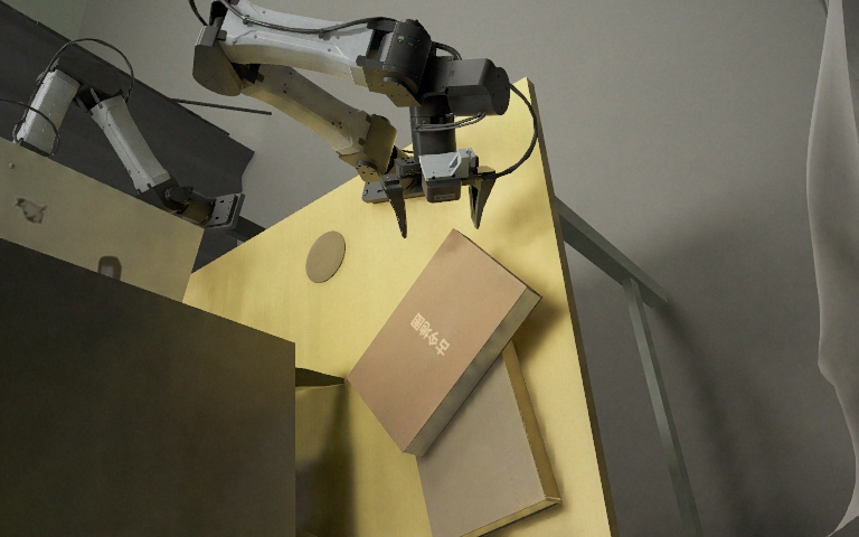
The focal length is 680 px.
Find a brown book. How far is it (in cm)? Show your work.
Position in the image: (427, 391)
Endpoints: (379, 421), (498, 261)
Size in pixels = √((498 − 379)² + (421 − 261)²) = 199 px
Actual size ≈ 26.8 cm
Distance = focal length × actual size ÷ size in pixels = 680 × 26.8 ÷ 199 = 91.6 cm
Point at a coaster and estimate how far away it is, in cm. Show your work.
Position in the image: (328, 254)
Endpoints: (310, 279), (341, 233)
Size in pixels = √((341 − 310)² + (279 − 233)²) = 55 px
Actual size ≈ 10.2 cm
Distance = focal length × actual size ÷ size in pixels = 680 × 10.2 ÷ 55 = 126.1 cm
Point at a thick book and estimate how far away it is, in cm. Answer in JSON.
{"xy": [480, 467], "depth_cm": 84.4}
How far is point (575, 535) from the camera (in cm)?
78.1
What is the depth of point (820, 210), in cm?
27.8
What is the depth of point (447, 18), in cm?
254.0
